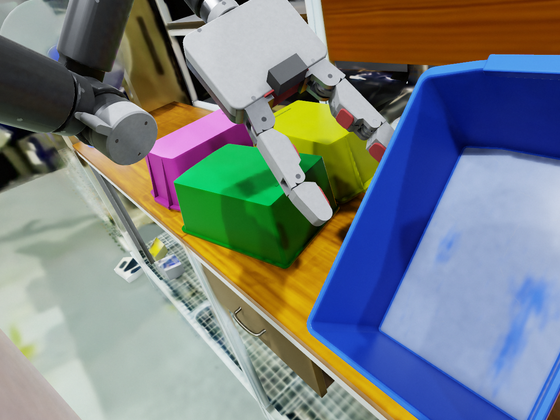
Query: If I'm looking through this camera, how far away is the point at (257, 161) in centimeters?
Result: Roughly 80.1 centimeters.
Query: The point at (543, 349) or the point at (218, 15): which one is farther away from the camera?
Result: The point at (218, 15).
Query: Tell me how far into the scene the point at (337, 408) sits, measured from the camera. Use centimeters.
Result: Roughly 124.7 centimeters.
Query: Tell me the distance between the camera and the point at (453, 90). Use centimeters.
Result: Roughly 40.7 centimeters.
